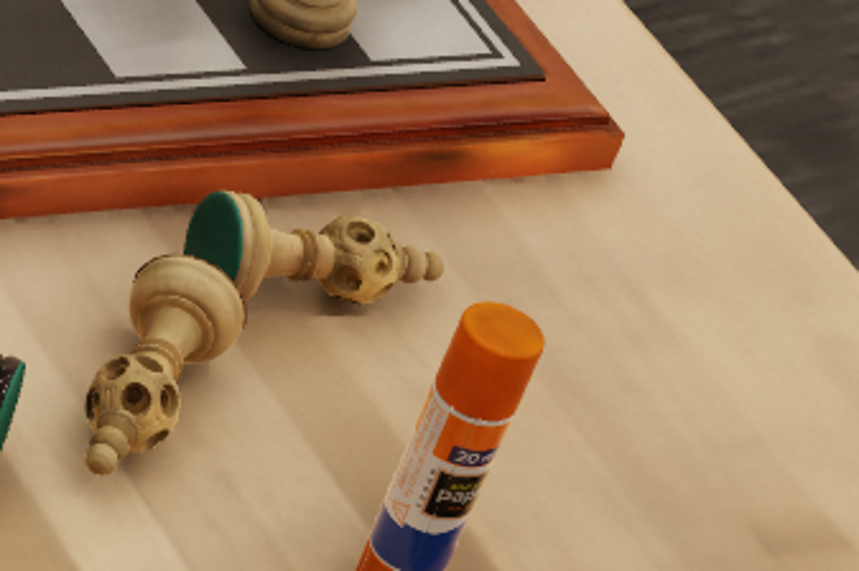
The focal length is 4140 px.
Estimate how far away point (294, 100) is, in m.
1.079
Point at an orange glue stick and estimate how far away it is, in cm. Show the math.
Position in the image: (452, 485)
Edges: (387, 487), (466, 520)
Apparent size = sqrt((466 - 387)^2 + (520 - 487)^2) = 86 px
Physical size: about 2.0 cm
Depth = focal length * physical size / apparent size = 4140 * 2.0 / 86 = 96.3 cm
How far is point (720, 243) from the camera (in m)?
1.125
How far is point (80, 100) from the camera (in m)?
1.046
